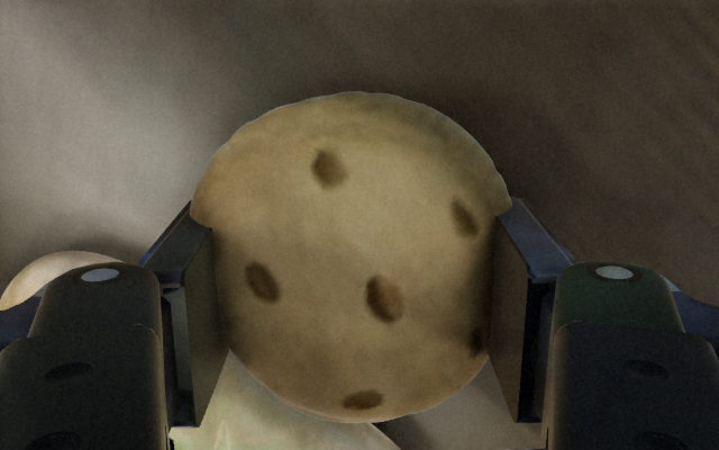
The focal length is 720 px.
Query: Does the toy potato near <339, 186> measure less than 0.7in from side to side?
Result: No.
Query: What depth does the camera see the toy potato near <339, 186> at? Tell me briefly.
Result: Approximately 3.9in.
